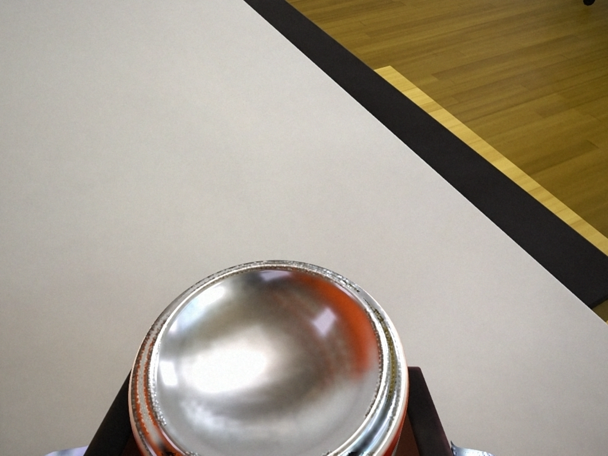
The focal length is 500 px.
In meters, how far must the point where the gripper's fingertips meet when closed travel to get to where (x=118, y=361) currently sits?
0.148

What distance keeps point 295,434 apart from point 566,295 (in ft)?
0.799

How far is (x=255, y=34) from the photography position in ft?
1.634

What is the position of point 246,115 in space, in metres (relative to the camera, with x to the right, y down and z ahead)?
(-0.047, -0.091, 0.401)

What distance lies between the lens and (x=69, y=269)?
290 millimetres

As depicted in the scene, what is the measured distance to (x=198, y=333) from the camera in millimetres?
107

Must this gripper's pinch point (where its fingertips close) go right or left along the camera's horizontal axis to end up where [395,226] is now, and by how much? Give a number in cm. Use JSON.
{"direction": "right", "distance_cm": 6.5}

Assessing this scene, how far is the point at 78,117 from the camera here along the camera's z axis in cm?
39.5

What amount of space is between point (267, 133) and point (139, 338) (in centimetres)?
19.0

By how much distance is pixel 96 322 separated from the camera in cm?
26.7

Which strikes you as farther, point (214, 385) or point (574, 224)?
point (574, 224)

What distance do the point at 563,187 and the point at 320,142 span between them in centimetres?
153.5

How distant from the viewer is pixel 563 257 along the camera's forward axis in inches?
12.94

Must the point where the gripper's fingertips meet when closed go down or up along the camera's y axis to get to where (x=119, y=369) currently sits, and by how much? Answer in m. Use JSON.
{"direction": "down", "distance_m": 0.028}

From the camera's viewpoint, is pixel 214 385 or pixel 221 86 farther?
pixel 221 86

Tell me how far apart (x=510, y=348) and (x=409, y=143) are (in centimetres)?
20.2

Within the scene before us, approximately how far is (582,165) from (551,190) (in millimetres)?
207

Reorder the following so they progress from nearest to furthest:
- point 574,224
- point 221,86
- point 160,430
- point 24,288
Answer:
point 160,430 → point 24,288 → point 221,86 → point 574,224

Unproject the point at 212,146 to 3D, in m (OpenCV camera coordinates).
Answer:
(-0.069, -0.061, 0.373)

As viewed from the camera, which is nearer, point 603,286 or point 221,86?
point 603,286

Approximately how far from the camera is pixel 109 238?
308mm

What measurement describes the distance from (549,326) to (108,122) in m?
0.340

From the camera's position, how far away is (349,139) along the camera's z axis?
38.1 centimetres

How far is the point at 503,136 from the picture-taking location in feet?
6.052

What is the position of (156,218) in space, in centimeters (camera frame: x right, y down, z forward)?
(-9.5, -0.6, 32.0)

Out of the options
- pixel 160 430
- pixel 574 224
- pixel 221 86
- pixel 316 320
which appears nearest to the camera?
pixel 160 430

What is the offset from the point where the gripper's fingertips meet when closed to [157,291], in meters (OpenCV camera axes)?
(-0.076, -0.006, 0.147)
